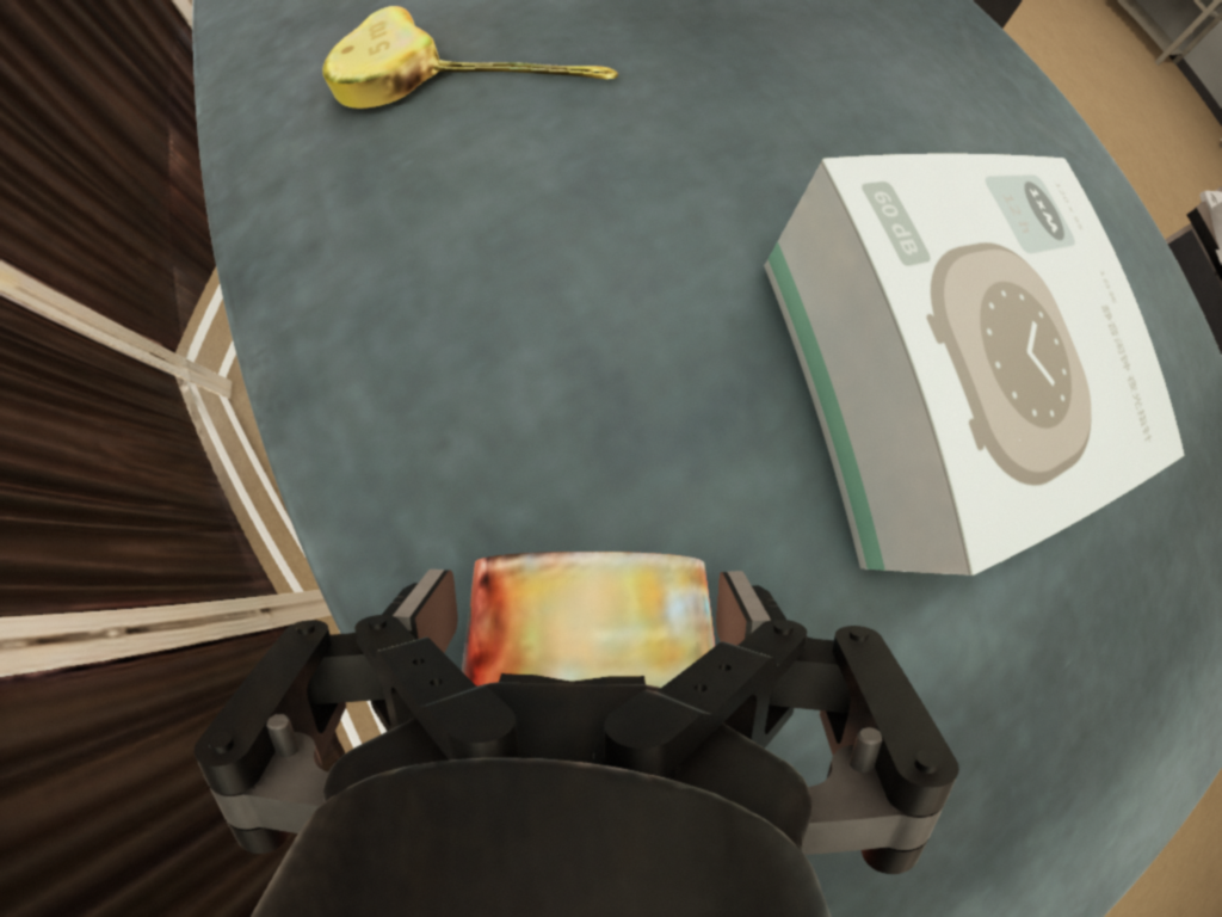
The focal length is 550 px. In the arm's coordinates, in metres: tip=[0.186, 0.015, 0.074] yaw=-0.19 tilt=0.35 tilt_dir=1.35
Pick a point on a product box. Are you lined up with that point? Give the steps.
Product box: at (956, 277)
Going straight down, the gripper lands at: (588, 584)
Offset right in the image ≈ 0.139 m
Offset up in the image ≈ 0.110 m
Image right, in the arm's axes = (cos(yaw), sin(yaw)) = (cos(-0.19), sin(-0.19)) = (0.982, -0.189)
Image up, in the arm's axes = (-sin(yaw), cos(yaw)) = (0.189, 0.982)
Move = offset right * image right + offset up * image up = 0.139 * (0.982, -0.189) + 0.110 * (0.189, 0.982) = (0.157, 0.082) m
New position = tip + move = (0.186, 0.015) + (0.157, 0.082) = (0.343, 0.097) m
Length of the move = sqrt(0.157^2 + 0.082^2) = 0.177 m
Lined up (within 0.02 m)? 0.177 >= 0.02, so no
